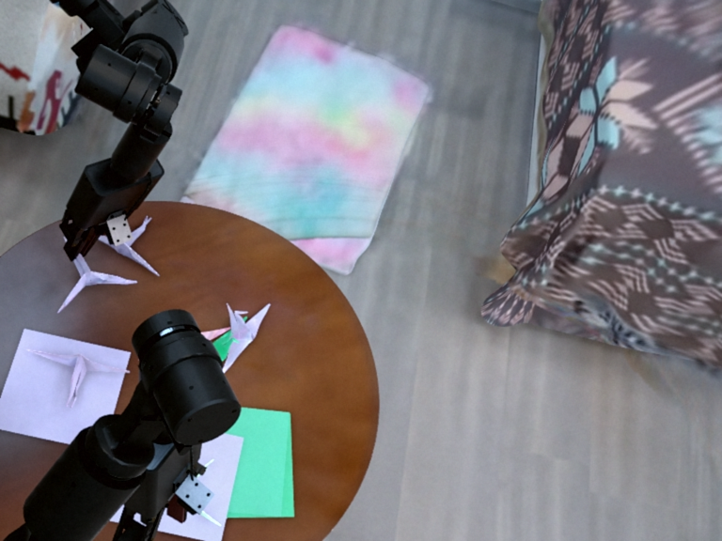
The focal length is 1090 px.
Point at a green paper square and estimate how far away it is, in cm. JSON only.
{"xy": [263, 429], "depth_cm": 146.9}
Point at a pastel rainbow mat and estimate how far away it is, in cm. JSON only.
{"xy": [339, 165], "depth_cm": 244.0}
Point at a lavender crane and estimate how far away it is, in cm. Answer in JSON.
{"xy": [79, 262], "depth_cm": 147.8}
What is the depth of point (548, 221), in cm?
214.5
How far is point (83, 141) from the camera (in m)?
2.339
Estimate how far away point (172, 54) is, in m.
1.292
